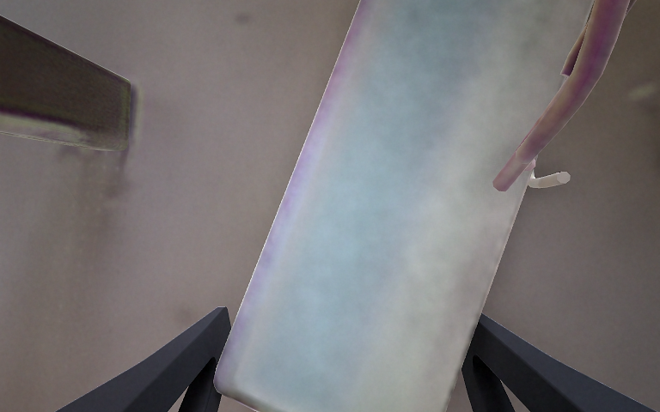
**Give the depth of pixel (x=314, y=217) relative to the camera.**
It's about 92 millimeters away.

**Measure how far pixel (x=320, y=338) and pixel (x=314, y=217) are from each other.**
It comes to 32 millimeters.

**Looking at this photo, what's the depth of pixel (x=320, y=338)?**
It's roughly 89 millimeters from the lens.

